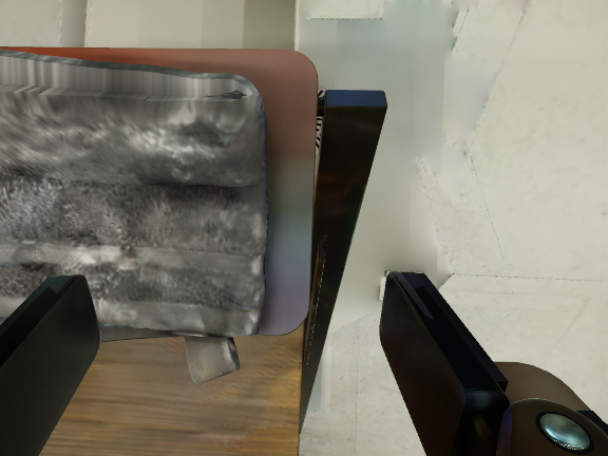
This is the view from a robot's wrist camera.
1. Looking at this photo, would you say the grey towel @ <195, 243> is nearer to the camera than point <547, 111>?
yes
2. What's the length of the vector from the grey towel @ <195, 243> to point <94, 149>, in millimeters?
60 mm
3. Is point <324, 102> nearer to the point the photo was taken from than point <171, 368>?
yes
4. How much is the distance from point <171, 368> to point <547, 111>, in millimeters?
1132 mm
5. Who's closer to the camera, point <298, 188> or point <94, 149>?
point <94, 149>
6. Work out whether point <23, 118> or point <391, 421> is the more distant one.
point <391, 421>
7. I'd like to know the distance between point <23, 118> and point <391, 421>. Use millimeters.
1092 mm
